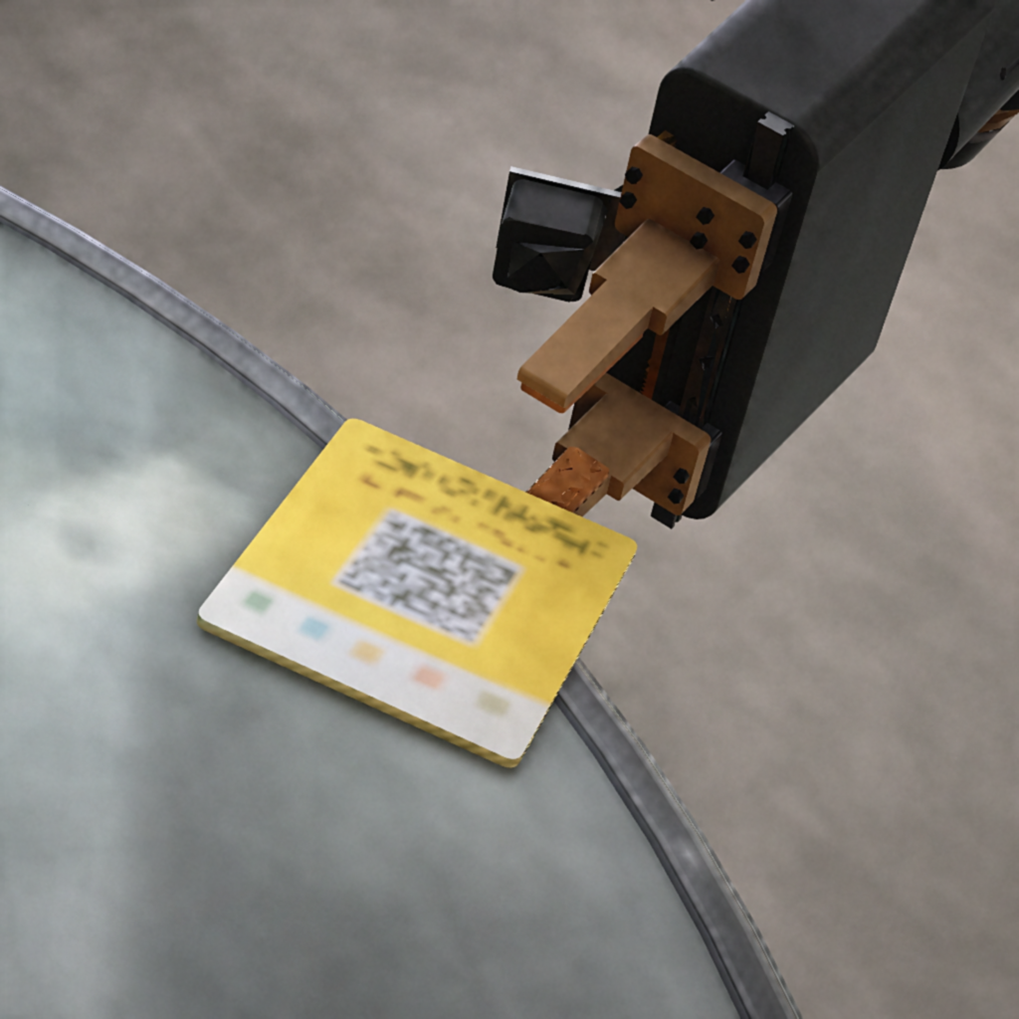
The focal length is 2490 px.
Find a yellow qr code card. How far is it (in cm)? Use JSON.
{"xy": [472, 555], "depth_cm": 57.9}
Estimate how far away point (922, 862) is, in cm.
157.2
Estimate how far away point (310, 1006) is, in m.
0.476
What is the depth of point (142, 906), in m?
0.484
